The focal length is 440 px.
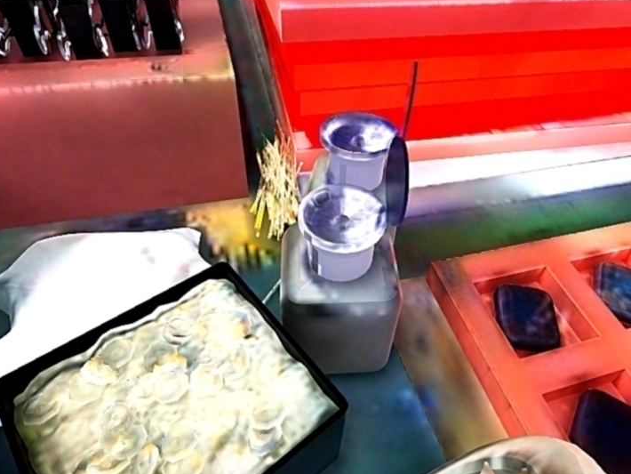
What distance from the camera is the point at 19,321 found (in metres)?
0.243

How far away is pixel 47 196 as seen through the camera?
29.5 centimetres

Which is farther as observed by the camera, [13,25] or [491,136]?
[491,136]

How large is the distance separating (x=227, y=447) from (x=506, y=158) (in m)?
0.317

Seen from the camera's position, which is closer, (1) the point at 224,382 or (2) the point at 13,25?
(1) the point at 224,382

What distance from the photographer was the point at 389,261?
20.5 cm

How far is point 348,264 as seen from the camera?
0.613 feet

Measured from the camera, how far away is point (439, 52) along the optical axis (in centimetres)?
31.6

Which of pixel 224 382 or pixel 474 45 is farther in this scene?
pixel 474 45

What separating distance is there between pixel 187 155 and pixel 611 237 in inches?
11.23

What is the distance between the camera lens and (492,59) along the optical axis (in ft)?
1.080

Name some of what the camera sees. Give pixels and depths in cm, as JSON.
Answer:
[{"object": "black open box", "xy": [312, 461], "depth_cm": 17.9}]

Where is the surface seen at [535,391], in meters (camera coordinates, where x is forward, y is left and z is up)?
(0.209, -0.107, -0.075)

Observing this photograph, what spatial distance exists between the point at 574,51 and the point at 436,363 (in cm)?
27.7

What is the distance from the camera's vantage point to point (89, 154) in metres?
0.280

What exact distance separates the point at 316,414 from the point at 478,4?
0.879 feet

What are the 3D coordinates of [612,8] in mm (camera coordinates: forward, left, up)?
(304, -214, 164)

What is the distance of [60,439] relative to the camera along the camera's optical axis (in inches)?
6.69
